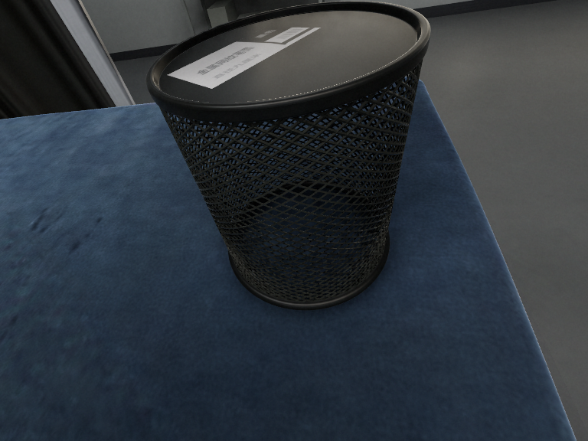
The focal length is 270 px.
Q: Is it the case that point (455, 416) lies farther from the camera than the mesh holder at (377, 42)?
A: Yep.
Q: Which is nearer to the camera, would you say: point (89, 295) or point (354, 399)?
A: point (354, 399)
Q: In this image, which is closer: point (351, 37) or point (493, 240)?
A: point (351, 37)
Q: the camera and point (547, 421) less than 20 cm apart?
A: Yep.
Q: Tell me how far it is between the mesh holder at (377, 42) and point (518, 351). [centimetres] Number only.
A: 12.0
